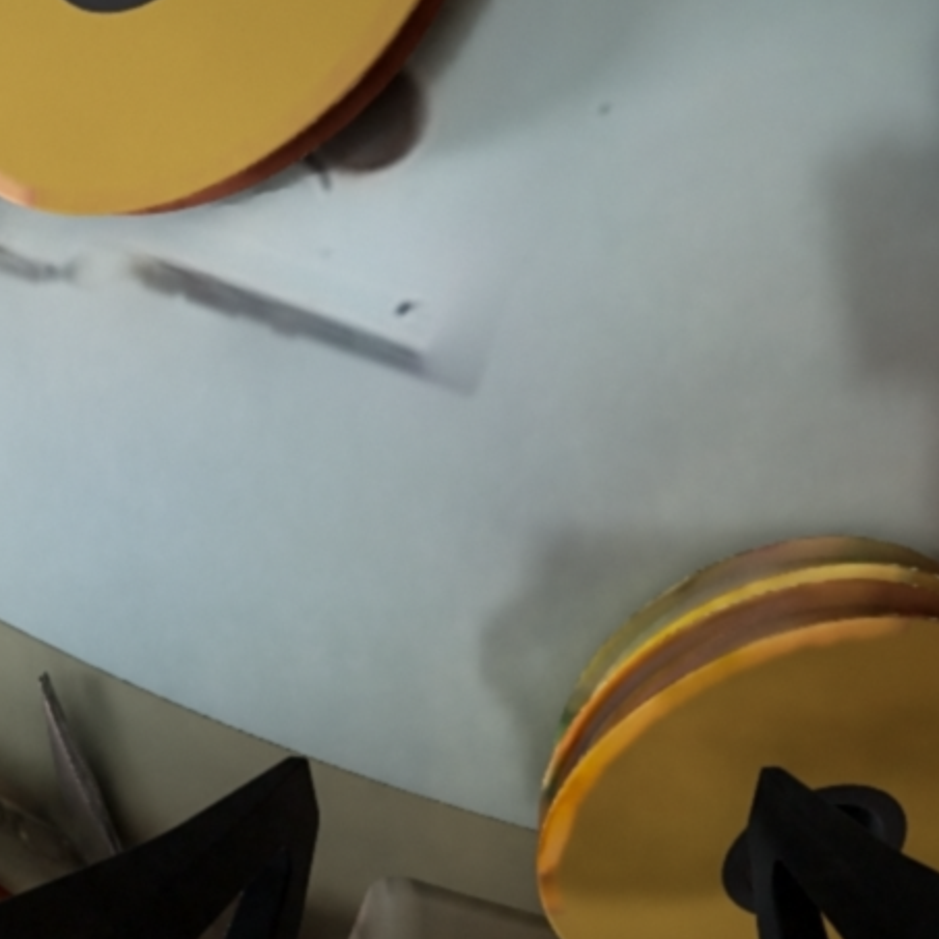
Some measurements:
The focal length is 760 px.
### How far ahead, along the approach direction, is the pink scissors seen at (71,784) from the gripper fingers in centimetres?
4.3 cm

### Estimate the left/right move needed to align the gripper with the pink scissors seen at (71,784). [centimetres]
12.7 cm to the left

### Figure out the distance from the fingertips to the surface at (583,577). [centimetres]
5.6 cm

### How far is the pink scissors seen at (71,784) displaced vertically from the end effector's aim, in the end effector frame in centimetres?
5.5 cm down

